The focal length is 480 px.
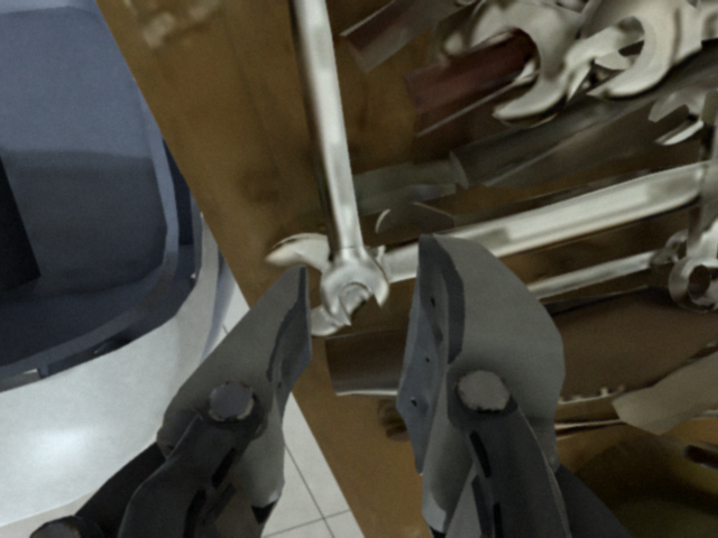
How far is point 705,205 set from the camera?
0.639 feet

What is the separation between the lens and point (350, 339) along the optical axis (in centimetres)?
22.6

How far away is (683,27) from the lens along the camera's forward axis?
0.165m

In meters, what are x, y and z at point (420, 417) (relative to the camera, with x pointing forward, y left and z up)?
(0.118, -0.015, -0.036)

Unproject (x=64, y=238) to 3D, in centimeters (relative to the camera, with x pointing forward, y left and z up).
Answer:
(41.0, 25.7, 2.7)

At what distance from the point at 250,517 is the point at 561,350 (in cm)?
6.3

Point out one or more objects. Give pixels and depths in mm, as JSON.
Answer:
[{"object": "long silver wrench", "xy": [670, 185], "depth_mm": 189}]

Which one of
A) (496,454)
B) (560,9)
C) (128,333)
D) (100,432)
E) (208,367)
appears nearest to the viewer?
(496,454)

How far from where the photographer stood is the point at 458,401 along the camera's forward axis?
0.246 feet

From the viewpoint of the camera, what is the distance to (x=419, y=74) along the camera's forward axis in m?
0.179

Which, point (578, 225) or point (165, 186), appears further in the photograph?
point (165, 186)

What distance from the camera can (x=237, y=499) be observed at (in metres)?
0.075

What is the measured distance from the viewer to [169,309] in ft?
1.553

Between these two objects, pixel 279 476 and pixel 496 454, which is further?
pixel 279 476

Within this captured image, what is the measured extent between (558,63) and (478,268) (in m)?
0.122

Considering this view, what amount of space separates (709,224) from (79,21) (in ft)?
1.394

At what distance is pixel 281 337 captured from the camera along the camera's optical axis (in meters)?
0.100

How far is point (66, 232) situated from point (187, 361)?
158 mm
